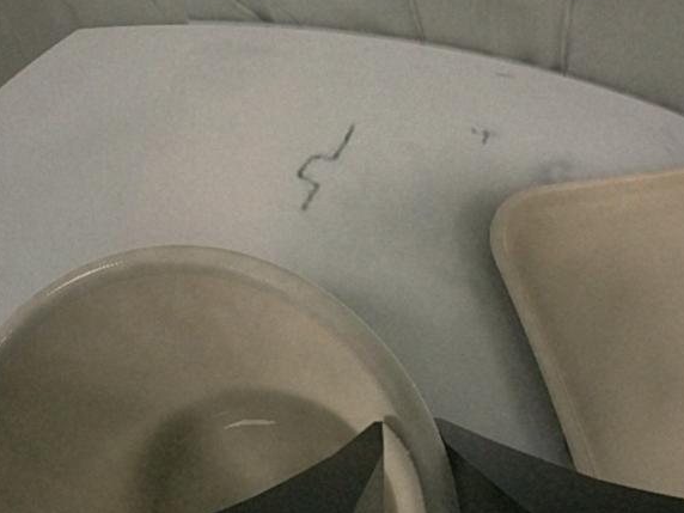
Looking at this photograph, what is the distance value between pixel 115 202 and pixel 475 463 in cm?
22.9

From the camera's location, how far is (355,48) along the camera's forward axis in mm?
297

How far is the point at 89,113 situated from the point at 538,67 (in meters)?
0.355

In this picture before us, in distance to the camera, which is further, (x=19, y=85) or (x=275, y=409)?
(x=19, y=85)

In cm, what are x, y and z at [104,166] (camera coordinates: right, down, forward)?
(-15.3, -5.4, 23.3)

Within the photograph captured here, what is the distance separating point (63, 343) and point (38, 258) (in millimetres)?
161

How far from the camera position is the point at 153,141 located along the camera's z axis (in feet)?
0.798

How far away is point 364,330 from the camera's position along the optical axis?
61 mm

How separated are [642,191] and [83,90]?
0.430 meters

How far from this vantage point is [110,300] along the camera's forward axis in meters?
0.078

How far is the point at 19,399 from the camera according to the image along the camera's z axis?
0.069 metres

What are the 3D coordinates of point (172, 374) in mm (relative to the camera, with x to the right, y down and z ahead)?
(-48, 34, 108)

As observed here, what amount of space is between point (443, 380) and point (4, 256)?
251 millimetres

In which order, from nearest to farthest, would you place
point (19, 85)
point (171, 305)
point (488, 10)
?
point (171, 305)
point (488, 10)
point (19, 85)

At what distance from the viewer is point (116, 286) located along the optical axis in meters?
0.076

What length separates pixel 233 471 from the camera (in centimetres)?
12.2

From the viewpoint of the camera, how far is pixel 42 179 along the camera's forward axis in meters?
0.234

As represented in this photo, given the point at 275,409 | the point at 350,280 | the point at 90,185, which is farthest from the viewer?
the point at 90,185

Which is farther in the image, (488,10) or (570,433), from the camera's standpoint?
(488,10)

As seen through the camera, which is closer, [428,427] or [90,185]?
[428,427]

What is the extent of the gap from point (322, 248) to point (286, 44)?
213mm

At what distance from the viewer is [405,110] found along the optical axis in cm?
24.2

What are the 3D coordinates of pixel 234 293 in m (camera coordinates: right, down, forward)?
(-0.020, 0.007, 0.078)
